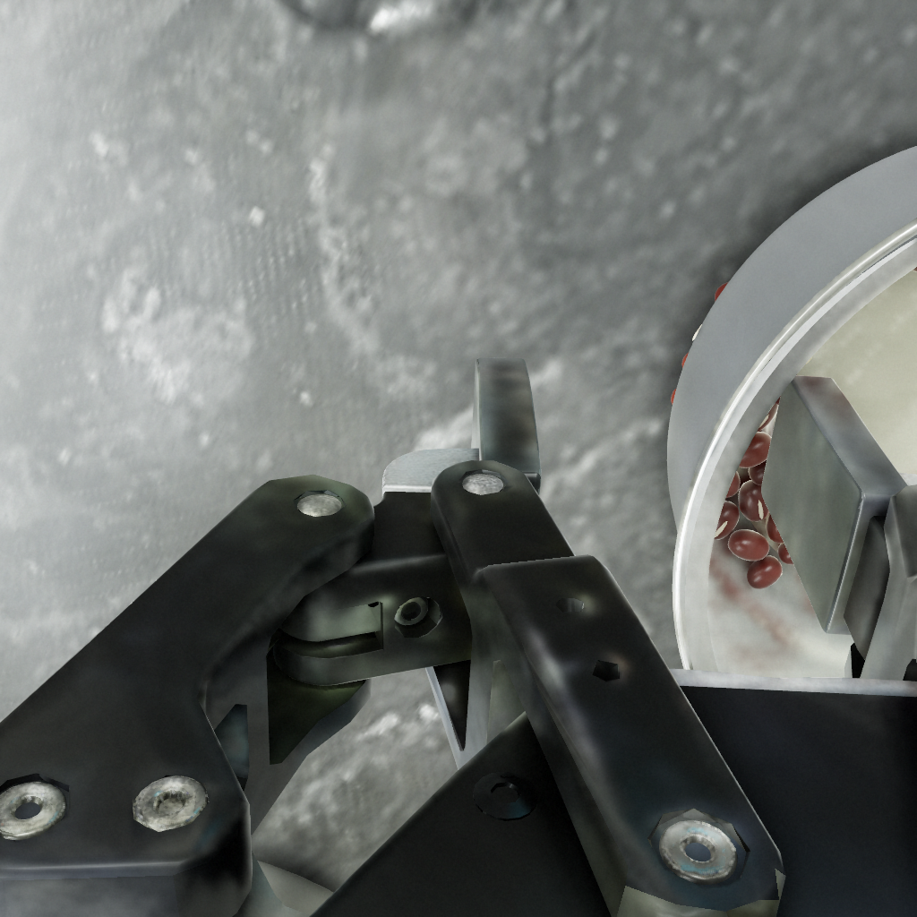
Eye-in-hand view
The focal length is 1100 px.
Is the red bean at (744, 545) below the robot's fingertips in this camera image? Yes
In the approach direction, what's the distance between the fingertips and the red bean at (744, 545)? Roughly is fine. 3 centimeters
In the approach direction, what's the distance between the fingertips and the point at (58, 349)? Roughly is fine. 4 centimeters
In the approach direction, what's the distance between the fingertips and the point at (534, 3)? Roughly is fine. 4 centimeters
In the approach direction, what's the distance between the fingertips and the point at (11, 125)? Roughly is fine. 4 centimeters
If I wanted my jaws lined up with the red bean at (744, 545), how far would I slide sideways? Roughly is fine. Right: 3 centimeters
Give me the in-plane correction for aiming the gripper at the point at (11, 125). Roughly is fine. Left: 11 centimeters; up: 4 centimeters
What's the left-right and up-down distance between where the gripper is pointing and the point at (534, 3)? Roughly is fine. Left: 2 centimeters; up: 6 centimeters
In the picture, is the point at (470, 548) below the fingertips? Yes
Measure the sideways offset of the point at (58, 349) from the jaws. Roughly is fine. Left: 11 centimeters
